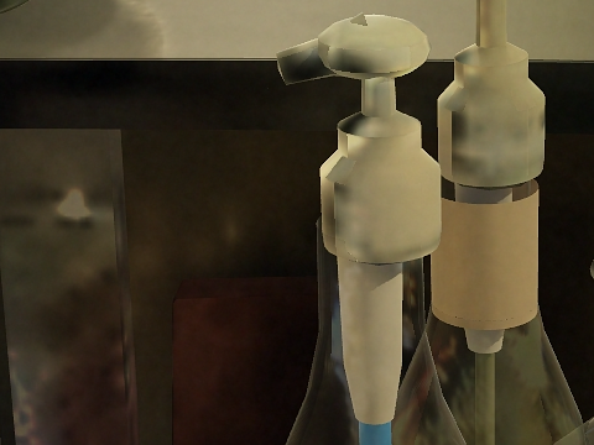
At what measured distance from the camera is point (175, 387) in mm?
930

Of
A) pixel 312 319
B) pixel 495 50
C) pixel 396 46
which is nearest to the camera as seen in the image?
pixel 396 46

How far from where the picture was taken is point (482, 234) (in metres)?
0.648

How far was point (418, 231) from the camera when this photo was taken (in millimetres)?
576

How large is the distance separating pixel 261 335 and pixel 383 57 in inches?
14.48

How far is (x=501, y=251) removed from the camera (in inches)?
25.60

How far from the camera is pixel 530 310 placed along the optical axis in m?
0.665

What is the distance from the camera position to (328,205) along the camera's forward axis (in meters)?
0.579

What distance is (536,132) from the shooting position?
25.29 inches

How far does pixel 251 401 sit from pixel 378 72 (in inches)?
15.22

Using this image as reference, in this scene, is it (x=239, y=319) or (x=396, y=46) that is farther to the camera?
(x=239, y=319)

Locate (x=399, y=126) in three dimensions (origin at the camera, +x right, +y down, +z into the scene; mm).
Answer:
(29, -27, 570)

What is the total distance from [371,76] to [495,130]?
81 millimetres

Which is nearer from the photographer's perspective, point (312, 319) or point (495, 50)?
point (495, 50)

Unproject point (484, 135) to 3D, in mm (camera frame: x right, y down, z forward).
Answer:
(59, -28, 636)

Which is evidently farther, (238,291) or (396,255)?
(238,291)

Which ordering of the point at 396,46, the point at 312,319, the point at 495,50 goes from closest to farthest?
1. the point at 396,46
2. the point at 495,50
3. the point at 312,319

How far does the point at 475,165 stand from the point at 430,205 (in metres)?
0.068

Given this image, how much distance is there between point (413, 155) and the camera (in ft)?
1.882

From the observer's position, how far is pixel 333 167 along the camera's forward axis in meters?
0.577

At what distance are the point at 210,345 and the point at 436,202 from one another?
355 mm

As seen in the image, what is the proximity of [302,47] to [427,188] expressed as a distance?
0.176 feet

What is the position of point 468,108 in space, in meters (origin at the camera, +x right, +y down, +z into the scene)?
(0.054, -0.036, 0.636)
